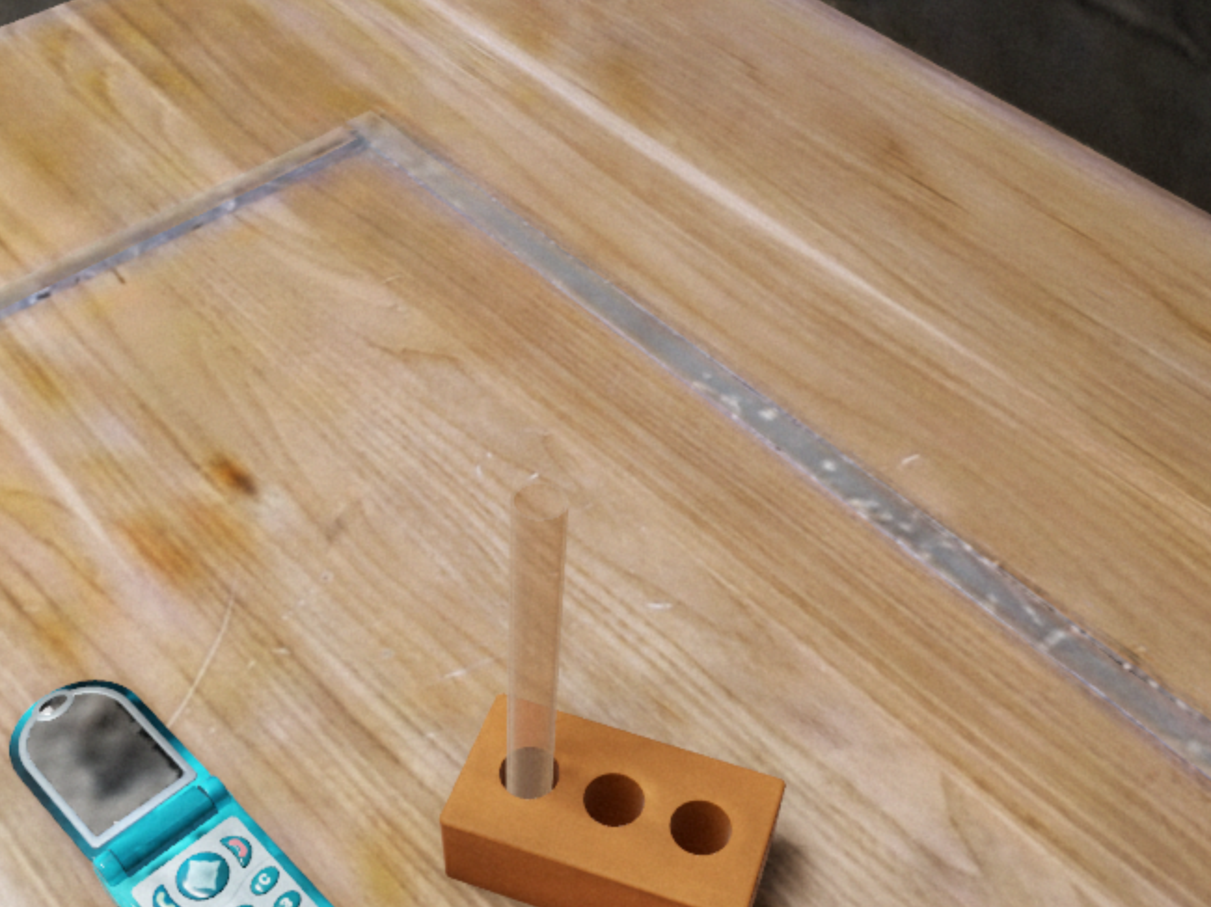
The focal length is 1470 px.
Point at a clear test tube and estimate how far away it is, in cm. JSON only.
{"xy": [533, 762], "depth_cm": 46.1}
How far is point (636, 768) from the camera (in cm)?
47.4
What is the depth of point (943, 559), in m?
0.58
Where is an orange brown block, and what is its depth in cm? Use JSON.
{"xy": [684, 874], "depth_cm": 45.0}
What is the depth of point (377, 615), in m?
0.56
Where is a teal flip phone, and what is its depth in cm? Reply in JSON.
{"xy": [235, 874], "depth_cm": 47.1}
